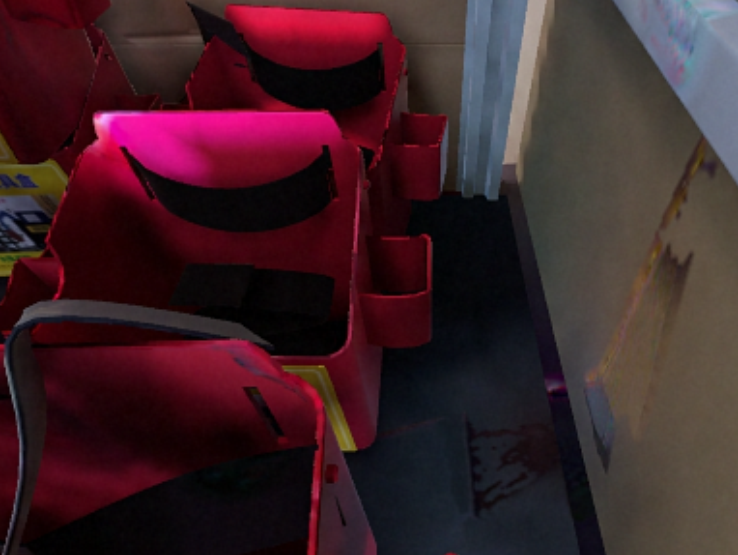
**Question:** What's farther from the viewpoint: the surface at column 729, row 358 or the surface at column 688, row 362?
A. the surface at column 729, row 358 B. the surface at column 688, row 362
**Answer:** B

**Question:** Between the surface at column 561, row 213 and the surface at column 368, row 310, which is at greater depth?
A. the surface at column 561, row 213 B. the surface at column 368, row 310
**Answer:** A

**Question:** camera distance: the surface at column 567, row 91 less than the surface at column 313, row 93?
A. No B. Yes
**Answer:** B

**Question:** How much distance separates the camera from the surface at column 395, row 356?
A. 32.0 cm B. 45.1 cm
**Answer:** A

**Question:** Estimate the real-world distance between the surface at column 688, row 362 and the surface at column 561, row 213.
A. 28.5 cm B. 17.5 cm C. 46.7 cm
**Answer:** B

